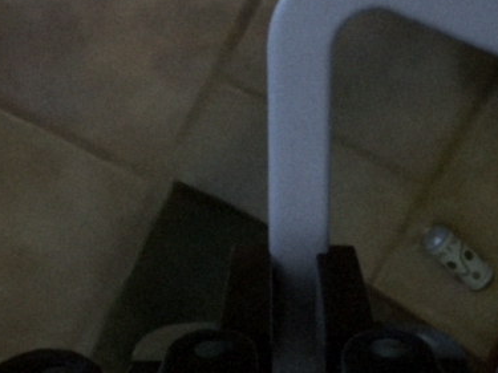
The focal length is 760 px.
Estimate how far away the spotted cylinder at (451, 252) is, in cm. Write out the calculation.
Actual span ≈ 9.8 cm
Edge pixels: (428, 232), (487, 282)
Apparent span = √((487 − 428)² + (282 − 232)²) = 77 px
Depth = focal length × actual span / apparent span = 760 × 9.8 / 77 = 96.7 cm
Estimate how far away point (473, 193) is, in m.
0.976
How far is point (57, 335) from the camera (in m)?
1.014
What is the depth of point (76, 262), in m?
0.989
